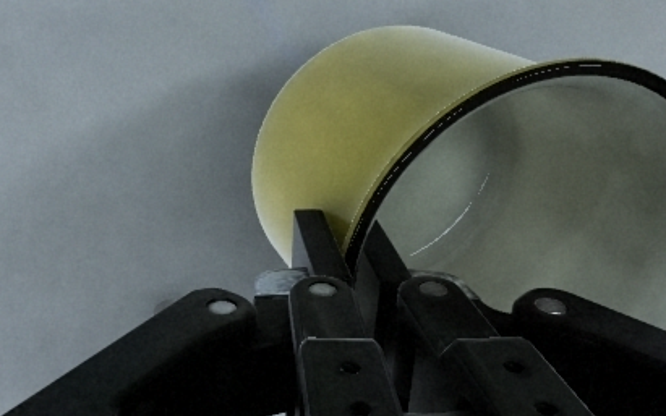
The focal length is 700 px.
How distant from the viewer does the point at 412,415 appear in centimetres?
10.2

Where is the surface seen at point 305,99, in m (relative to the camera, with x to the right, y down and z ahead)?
(-0.009, -0.030, 0.196)

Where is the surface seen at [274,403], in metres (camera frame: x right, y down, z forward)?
(-0.011, 0.034, 0.124)

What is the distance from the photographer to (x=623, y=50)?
31.0 cm

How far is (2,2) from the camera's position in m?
0.217

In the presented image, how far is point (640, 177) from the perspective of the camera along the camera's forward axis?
191mm

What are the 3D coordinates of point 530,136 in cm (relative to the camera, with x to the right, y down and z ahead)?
(5.8, -2.2, 23.1)

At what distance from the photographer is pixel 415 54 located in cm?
18.5

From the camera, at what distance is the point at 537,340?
4.94 inches

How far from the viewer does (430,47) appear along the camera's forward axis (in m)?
0.188

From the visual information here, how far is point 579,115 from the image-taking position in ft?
0.652

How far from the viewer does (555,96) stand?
0.659 feet
